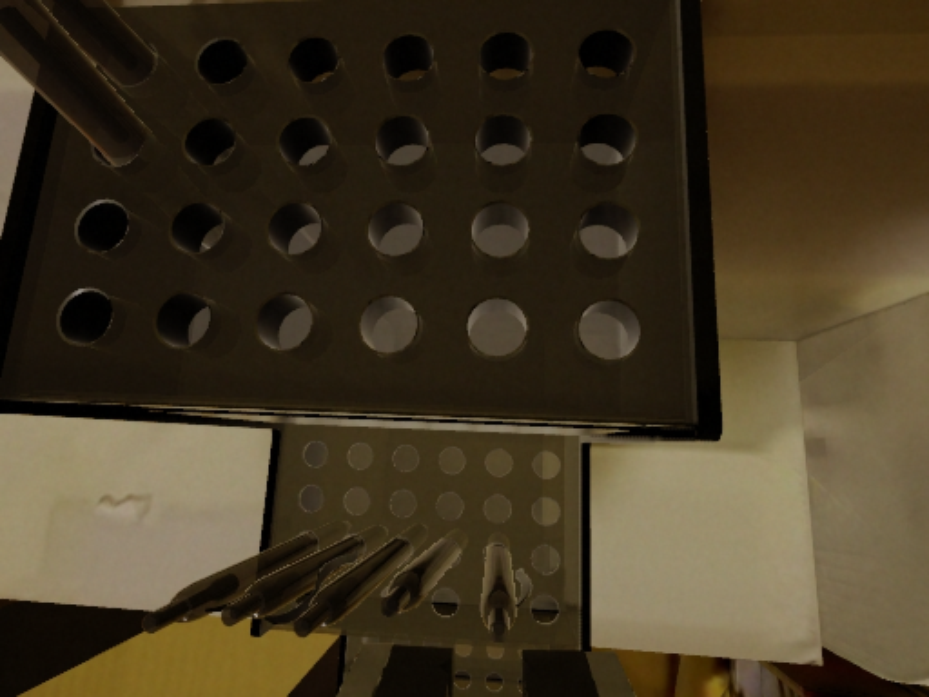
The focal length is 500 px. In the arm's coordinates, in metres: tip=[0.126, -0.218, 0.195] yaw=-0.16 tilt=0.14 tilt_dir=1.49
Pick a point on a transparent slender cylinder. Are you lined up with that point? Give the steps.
Transparent slender cylinder: at (369, 572)
Where the gripper would land: (497, 525)
Error right in the picture ≈ -0.041 m
Error up in the picture ≈ -0.002 m
Picture right, in the arm's axes = (cos(yaw), sin(yaw)) = (cos(-0.16), sin(-0.16)) = (0.987, -0.159)
Picture up, in the arm's axes = (-sin(yaw), cos(yaw)) = (0.159, 0.987)
Move = error right × picture right + error up × picture up = -0.041 × (0.987, -0.159) + (-0.002) × (0.159, 0.987) = (-0.041, 0.005) m
Target = tip + move = (0.126, -0.218) + (-0.041, 0.005) = (0.085, -0.213) m
Length of the move = √((-0.041)² + 0.005²) = 0.041 m
Lined up (within 0.02 m)? 0.041 ≥ 0.02, so no
